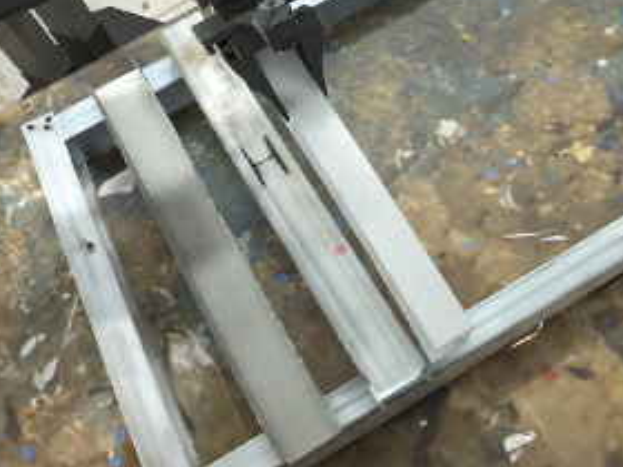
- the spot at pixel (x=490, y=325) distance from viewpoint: 0.757 m
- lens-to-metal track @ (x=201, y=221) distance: 0.851 m
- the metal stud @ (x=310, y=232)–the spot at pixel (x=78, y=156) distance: 0.320 m
